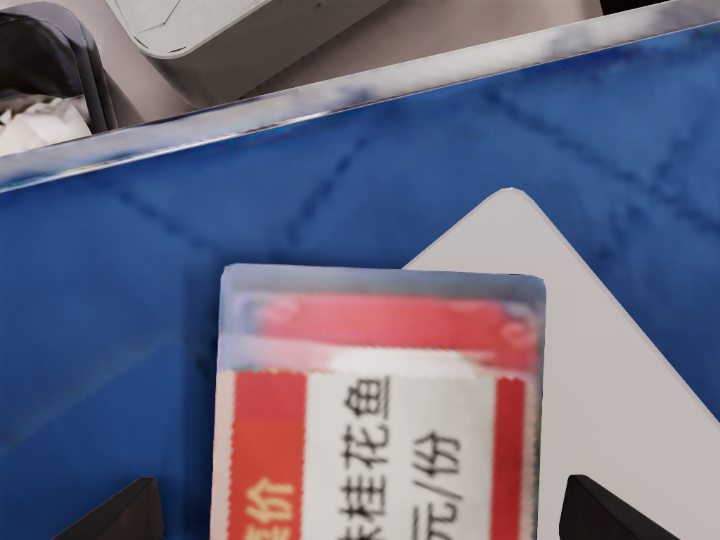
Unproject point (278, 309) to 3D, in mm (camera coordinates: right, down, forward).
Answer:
(-15, 7, 107)

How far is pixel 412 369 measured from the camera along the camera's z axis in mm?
106

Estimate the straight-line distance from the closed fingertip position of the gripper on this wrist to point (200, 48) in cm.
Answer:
63.5

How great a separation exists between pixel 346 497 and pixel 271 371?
2.7 cm

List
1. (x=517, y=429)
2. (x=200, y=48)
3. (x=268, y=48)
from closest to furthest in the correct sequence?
1. (x=517, y=429)
2. (x=200, y=48)
3. (x=268, y=48)

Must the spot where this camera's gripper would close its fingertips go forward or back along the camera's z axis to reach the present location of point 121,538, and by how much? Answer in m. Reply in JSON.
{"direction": "back", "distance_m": 0.017}

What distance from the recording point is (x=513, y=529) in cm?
10.6

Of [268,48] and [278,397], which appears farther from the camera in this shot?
[268,48]

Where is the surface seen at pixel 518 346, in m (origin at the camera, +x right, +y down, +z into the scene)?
(0.029, 0.014, 0.106)

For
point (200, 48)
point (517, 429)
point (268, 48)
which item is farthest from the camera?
point (268, 48)

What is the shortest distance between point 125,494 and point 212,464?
0.016m

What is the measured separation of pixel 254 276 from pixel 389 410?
0.035 meters

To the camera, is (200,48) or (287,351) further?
(200,48)

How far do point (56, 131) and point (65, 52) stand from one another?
87 mm

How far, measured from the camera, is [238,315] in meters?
0.107

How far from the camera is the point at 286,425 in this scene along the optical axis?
0.107m

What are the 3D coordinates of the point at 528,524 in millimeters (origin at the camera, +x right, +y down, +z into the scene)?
(31, 46, 106)

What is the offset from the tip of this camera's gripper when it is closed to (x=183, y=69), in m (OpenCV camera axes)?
(-0.204, -0.275, 0.562)

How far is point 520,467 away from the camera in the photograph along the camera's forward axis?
0.106 metres

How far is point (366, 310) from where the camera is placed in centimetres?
10.7

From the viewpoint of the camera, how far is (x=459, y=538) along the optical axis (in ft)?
0.348

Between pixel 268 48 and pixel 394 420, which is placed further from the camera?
pixel 268 48

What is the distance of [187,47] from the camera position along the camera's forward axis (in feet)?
2.089

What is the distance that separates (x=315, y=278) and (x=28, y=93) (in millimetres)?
733

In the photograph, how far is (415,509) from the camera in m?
0.106

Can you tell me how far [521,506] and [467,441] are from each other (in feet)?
0.050

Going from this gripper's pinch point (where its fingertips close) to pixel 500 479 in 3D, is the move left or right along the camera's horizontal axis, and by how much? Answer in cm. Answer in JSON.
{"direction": "right", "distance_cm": 2.6}
